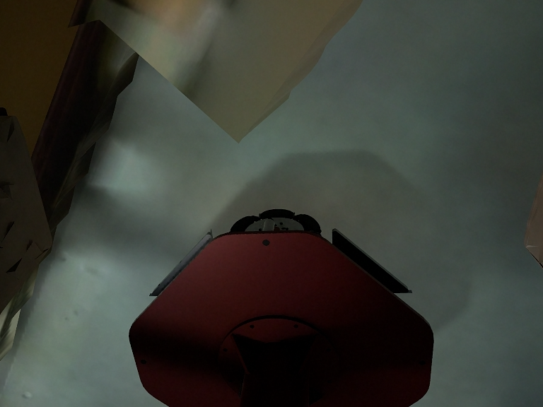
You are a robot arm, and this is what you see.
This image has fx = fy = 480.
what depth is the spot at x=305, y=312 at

92.9 centimetres

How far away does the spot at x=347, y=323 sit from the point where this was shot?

93.2 centimetres

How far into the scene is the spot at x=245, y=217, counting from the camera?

104.7 centimetres

